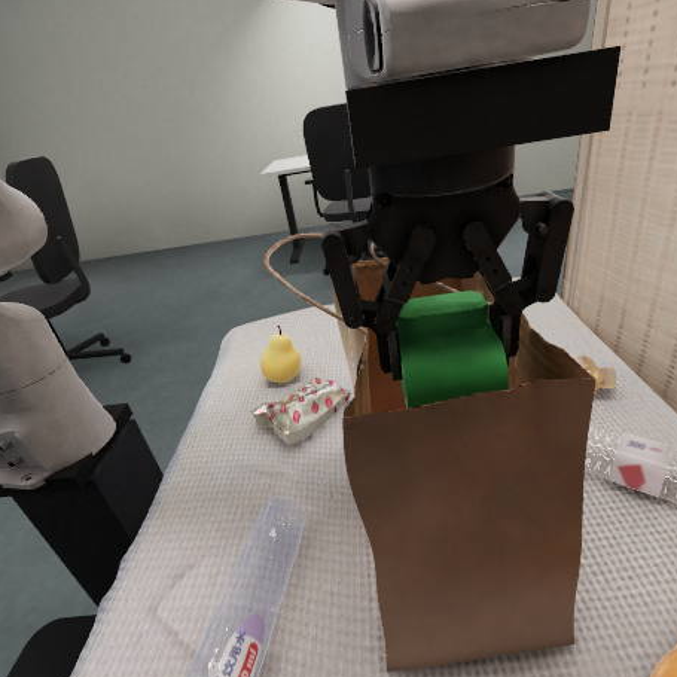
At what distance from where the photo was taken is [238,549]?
0.506 m

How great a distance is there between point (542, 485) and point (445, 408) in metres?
0.099

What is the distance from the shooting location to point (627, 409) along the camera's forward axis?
59.2 centimetres

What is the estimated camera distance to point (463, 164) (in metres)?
0.193

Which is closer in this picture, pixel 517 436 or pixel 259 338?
pixel 517 436

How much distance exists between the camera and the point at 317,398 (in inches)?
26.99

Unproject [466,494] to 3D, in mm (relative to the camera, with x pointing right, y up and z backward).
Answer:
(86, -104, -284)

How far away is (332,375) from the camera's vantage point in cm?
78.9

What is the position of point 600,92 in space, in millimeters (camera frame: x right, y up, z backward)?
(89, 83, -144)

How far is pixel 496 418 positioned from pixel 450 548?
0.387ft

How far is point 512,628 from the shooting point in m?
0.352

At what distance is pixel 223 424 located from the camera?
2.345ft

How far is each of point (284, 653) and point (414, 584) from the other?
175 mm

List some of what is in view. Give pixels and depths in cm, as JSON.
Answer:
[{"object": "clear plastic bottle", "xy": [228, 676], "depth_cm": 34.6}, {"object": "silver snack packet", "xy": [319, 402], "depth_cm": 67.9}, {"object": "yellow pear", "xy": [283, 362], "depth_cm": 76.2}, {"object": "brown paper bag", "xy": [459, 548], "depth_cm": 30.6}]

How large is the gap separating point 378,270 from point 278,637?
38.3 cm

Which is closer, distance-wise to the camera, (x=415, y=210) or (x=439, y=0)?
(x=439, y=0)

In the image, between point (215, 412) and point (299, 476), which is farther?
point (215, 412)

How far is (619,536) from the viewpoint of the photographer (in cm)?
44.0
